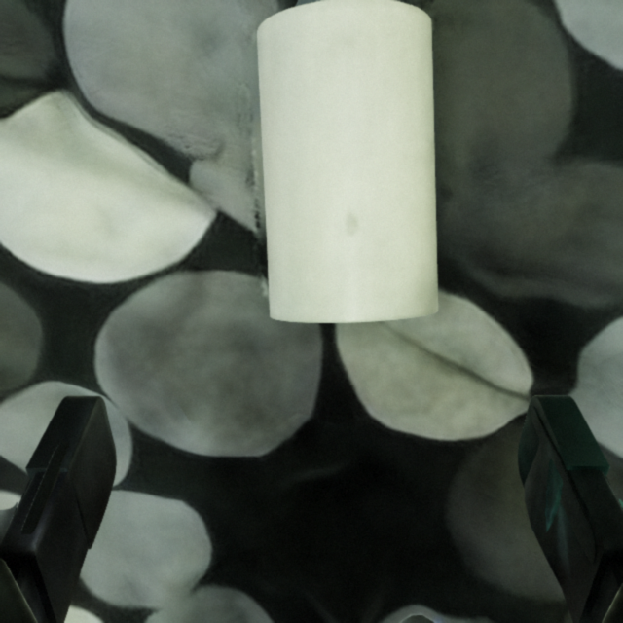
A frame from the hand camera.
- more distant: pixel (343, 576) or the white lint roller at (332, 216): Pixel (343, 576).
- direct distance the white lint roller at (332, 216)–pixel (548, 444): 4.4in.
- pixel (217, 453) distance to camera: 10.1in.
